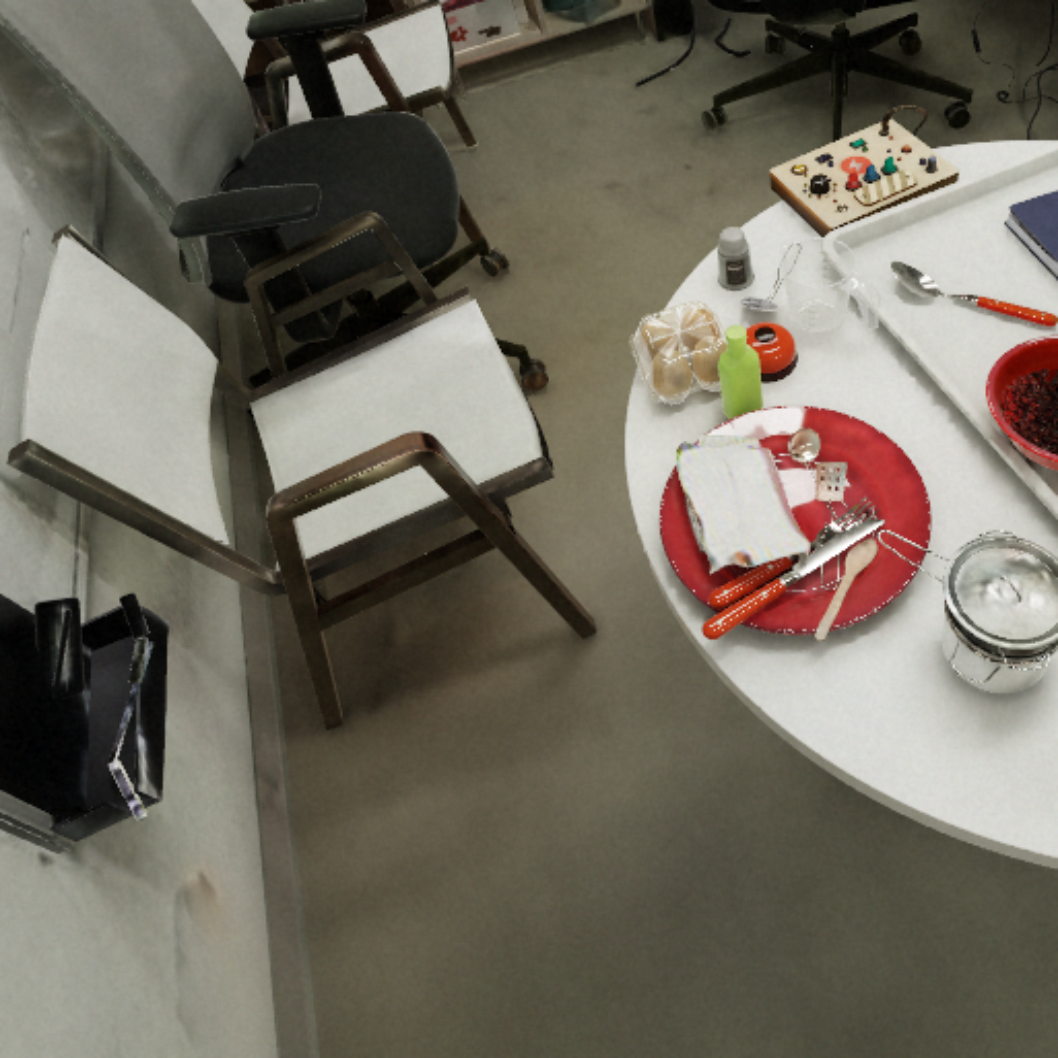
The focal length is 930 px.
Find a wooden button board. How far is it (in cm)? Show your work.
Location: (809, 186)
Edge pixels: (788, 205), (929, 147)
Size in the image = √((929 - 788)² + (205 - 147)²) = 152 px
Actual size ≈ 20.2 cm
Distance = focal length × actual size / size in the image = 930 × 20.2 / 152 = 123.6 cm
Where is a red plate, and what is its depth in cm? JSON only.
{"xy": [891, 485], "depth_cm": 89.9}
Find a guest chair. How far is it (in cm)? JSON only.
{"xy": [415, 71], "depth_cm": 226.7}
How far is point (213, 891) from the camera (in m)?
1.213
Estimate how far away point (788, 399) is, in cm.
100.6
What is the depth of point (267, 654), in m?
1.703
